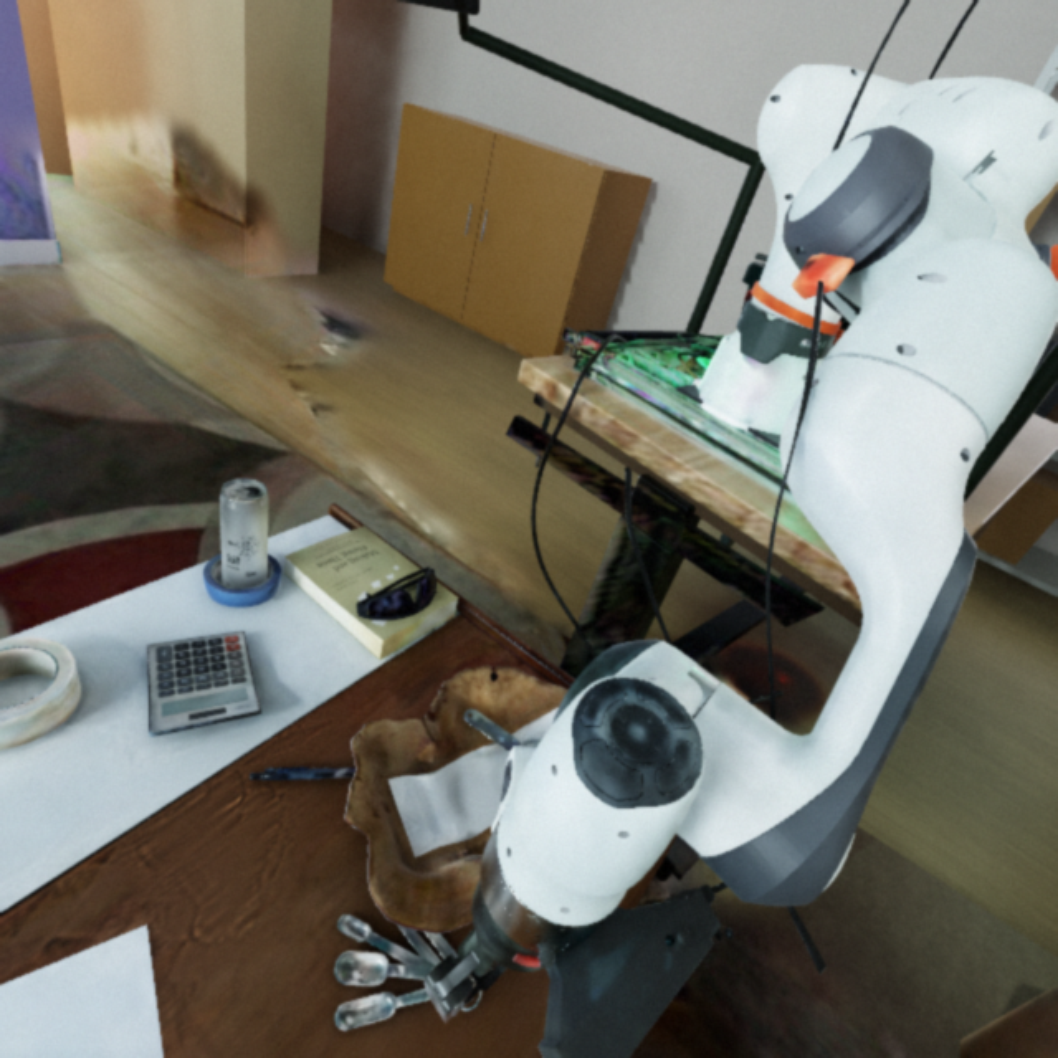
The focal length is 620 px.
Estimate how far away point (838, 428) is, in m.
0.367
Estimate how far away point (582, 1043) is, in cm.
35.1
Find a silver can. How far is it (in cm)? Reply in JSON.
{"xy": [242, 528], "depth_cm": 76.3}
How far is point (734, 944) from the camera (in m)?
1.015
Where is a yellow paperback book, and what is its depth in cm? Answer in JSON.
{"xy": [326, 564], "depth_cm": 87.1}
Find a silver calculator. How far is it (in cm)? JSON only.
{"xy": [225, 676], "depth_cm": 70.1}
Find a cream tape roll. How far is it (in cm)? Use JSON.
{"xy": [63, 690], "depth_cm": 61.4}
